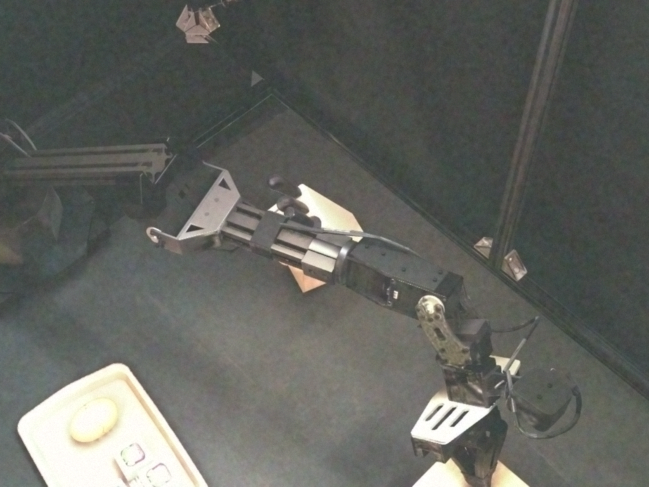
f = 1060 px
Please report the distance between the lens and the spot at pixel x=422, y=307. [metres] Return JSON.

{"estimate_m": 1.00}

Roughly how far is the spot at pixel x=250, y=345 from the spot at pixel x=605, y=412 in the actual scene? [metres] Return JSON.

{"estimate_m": 0.44}

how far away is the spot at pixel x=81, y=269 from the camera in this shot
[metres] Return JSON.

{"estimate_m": 1.39}

